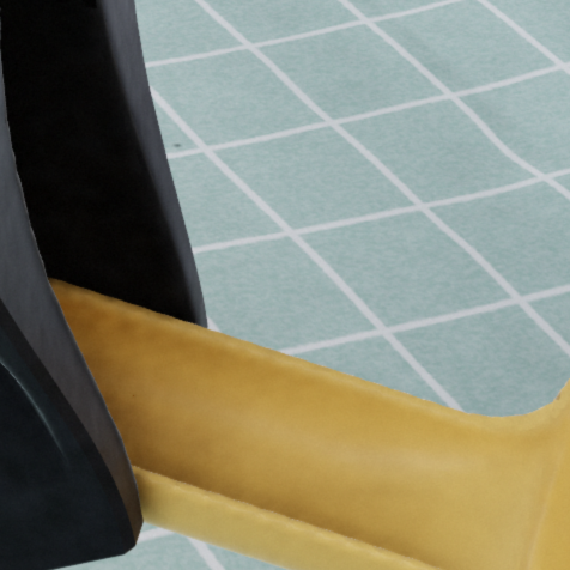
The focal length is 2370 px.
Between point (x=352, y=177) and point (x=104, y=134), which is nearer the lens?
point (x=104, y=134)
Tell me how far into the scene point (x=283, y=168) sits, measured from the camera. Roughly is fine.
approx. 63 cm
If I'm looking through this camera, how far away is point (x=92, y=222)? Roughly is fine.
approx. 29 cm
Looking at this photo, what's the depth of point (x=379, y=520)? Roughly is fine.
approx. 29 cm
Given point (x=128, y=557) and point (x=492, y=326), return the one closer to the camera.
point (x=128, y=557)
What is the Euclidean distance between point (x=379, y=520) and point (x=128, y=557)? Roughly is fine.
approx. 21 cm
